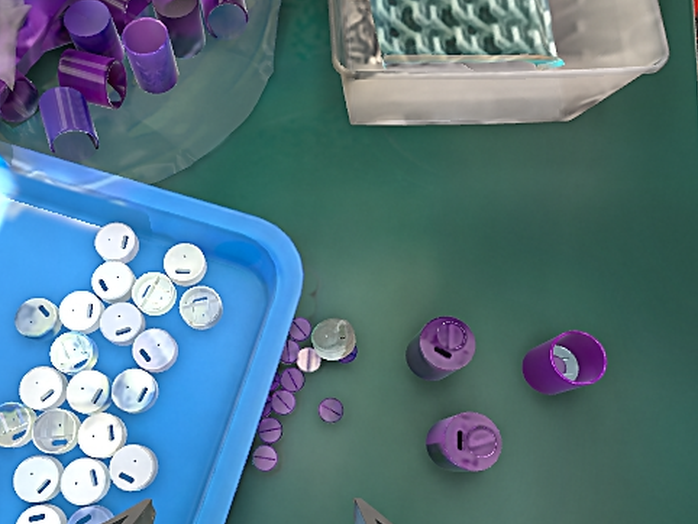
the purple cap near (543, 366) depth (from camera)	0.260 m
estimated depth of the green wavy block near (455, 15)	0.352 m
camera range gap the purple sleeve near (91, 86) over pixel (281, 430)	0.051 m
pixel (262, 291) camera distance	0.277 m
